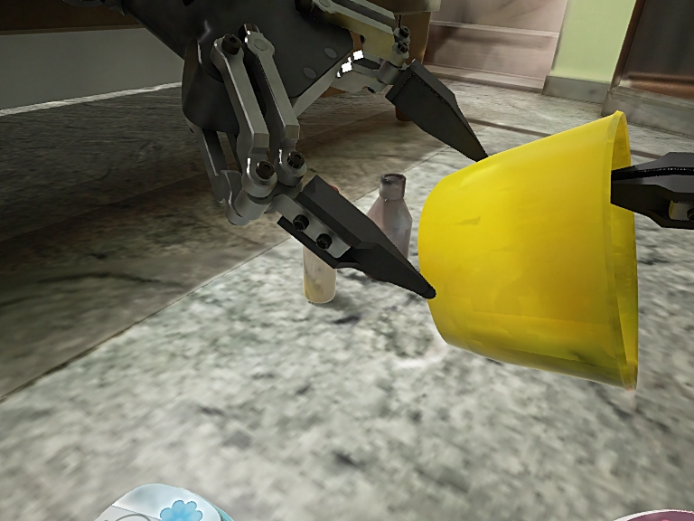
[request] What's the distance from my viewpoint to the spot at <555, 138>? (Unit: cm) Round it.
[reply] approx. 19 cm
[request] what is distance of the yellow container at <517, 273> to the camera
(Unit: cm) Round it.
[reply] approx. 17 cm
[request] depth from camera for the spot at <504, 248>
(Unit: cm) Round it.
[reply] approx. 17 cm
